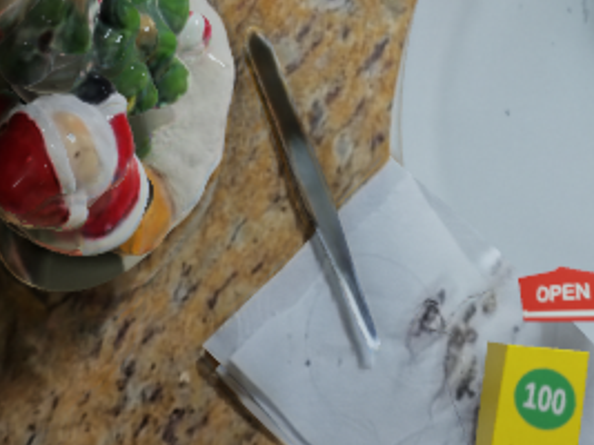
The metal tweezers at <323, 219> appears at a camera distance of 39.7 cm.
The point at <203, 136> lies at roughly 39.4 cm from the camera.
From the viewpoint of this photo, the point at <479, 256> is 40.0 cm away.
The distance of the point at <301, 125> from the metal tweezers at <323, 219> is about 3.3 cm.
